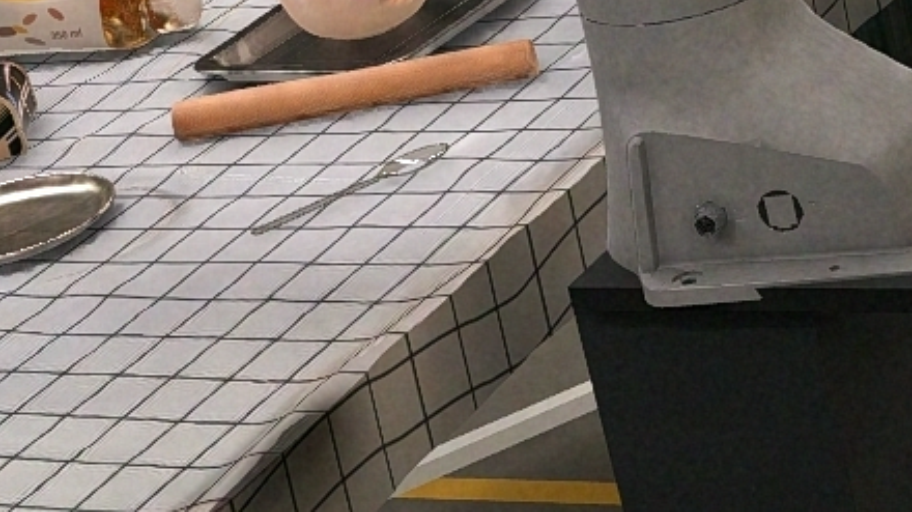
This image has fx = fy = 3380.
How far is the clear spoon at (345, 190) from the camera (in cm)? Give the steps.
True size: about 13.5 cm
Endpoints: (251, 231), (449, 146)
Size in pixels = sqrt((449 - 251)^2 + (231 - 146)^2) = 215 px
Depth = focal length * true size / size in pixels = 3380 * 13.5 / 215 = 212.2 cm
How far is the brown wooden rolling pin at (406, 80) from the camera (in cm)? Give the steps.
True size: about 24.2 cm
Endpoints: (172, 122), (536, 57)
Size in pixels = sqrt((536 - 172)^2 + (122 - 57)^2) = 370 px
Depth = focal length * true size / size in pixels = 3380 * 24.2 / 370 = 221.1 cm
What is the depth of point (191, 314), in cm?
191.2
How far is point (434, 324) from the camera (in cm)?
182.5
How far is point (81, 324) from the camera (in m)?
1.943
